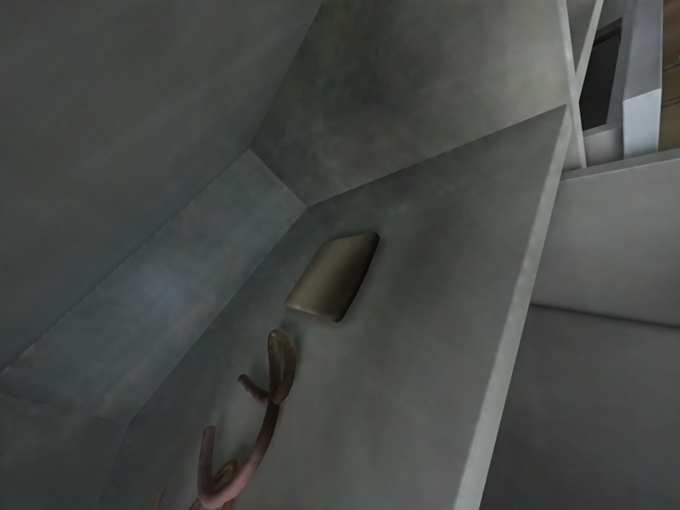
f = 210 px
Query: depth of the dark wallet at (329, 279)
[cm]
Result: 19.7 cm
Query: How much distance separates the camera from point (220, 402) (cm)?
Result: 20.2 cm
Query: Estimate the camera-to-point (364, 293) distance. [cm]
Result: 16.4 cm
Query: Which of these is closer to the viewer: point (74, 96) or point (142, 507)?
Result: Point (74, 96)
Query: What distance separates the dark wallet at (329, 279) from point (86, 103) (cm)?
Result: 16.8 cm
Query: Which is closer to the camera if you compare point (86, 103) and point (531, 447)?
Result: Point (86, 103)
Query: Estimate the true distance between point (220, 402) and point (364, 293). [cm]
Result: 18.1 cm
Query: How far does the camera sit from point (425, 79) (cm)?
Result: 18.6 cm
